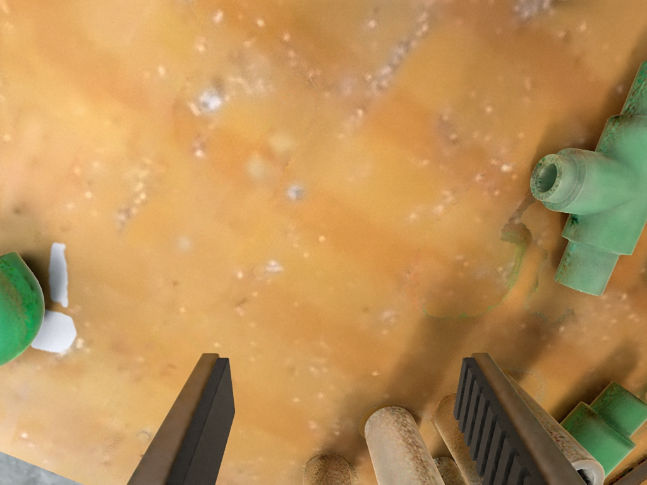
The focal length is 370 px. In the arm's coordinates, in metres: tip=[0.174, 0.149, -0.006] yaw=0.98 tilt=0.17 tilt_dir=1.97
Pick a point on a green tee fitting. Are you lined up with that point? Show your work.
Green tee fitting: at (595, 218)
Where the gripper would land: (322, 287)
Offset right in the picture ≈ 0.114 m
Offset up in the picture ≈ 0.036 m
Picture right, in the arm's axes = (cos(yaw), sin(yaw)) = (cos(0.98), sin(0.98)) = (0.557, 0.830)
Picture up, in the arm's axes = (-sin(yaw), cos(yaw)) = (-0.830, 0.557)
Move = offset right × picture right + offset up × picture up = 0.114 × (0.557, 0.830) + 0.036 × (-0.830, 0.557) = (0.034, 0.115) m
New position = tip + move = (0.174, 0.149) + (0.034, 0.115) = (0.208, 0.264) m
Distance to move = √(0.034² + 0.115²) = 0.120 m
Lined up (within 0.02 m)? 0.120 ≥ 0.02, so no
